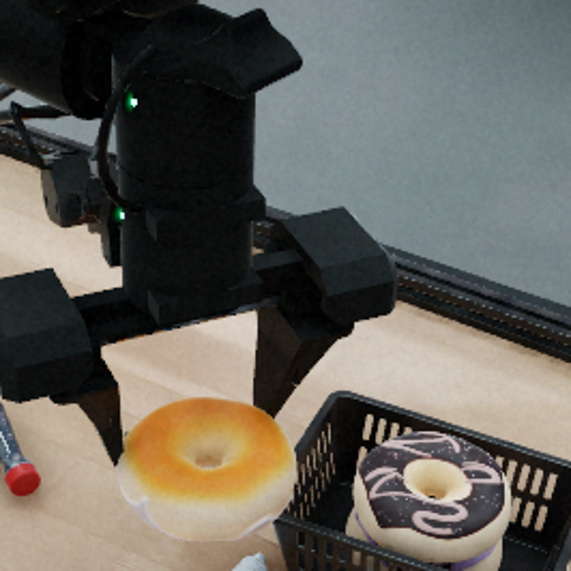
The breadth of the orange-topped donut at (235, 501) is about 3 inches.
